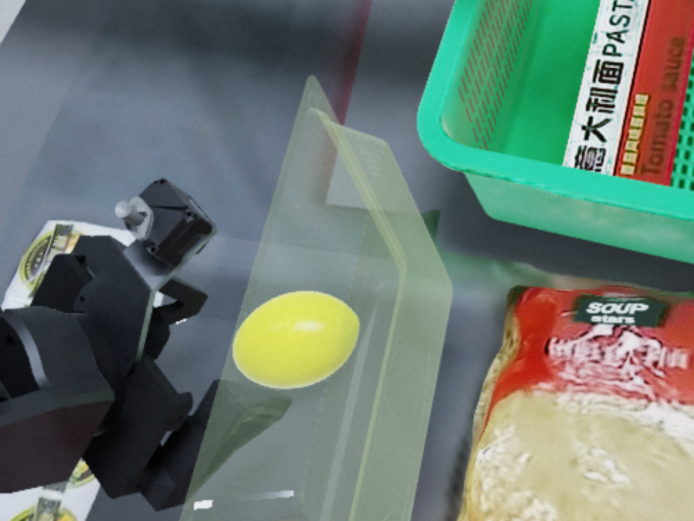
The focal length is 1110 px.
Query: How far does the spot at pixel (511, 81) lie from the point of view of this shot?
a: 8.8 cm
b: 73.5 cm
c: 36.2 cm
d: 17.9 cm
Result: b
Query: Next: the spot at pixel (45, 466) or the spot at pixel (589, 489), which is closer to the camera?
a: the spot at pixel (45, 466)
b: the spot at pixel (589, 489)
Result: a
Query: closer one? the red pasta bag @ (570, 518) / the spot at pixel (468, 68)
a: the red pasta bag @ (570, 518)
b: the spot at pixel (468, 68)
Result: a
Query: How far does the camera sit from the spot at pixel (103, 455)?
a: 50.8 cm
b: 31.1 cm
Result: a
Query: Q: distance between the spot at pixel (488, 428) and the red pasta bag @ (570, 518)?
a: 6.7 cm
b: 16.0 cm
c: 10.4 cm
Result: a
